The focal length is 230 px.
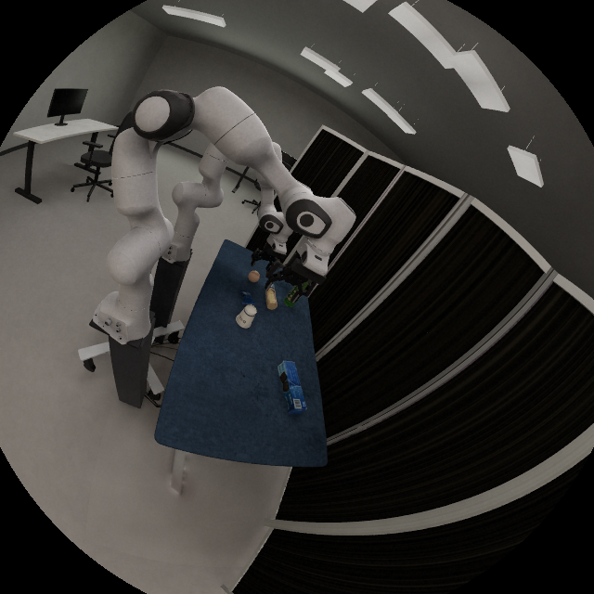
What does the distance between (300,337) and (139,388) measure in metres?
0.839

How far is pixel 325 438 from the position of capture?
782 mm

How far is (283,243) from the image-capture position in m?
1.088

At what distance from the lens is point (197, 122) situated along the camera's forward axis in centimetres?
31.9

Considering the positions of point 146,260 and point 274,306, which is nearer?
point 146,260

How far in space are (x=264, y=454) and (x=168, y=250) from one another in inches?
37.70

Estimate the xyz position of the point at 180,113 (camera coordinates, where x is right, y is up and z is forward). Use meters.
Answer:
(-0.201, 0.316, 0.269)

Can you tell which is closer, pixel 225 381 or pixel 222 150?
pixel 222 150

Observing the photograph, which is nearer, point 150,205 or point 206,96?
point 206,96

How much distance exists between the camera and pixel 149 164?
358mm

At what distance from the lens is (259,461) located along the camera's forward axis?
1.929 ft

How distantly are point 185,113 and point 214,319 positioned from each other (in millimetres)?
773

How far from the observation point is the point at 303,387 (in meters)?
0.924

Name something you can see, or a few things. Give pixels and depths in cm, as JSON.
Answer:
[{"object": "blue cookie box", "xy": [291, 380], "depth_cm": 85.3}]

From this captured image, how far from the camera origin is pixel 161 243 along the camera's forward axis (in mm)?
504

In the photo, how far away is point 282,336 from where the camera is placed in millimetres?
1081

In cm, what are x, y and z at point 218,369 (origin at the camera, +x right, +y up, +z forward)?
(-28.0, -26.1, 75.9)

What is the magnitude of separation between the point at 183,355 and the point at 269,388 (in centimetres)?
34.6
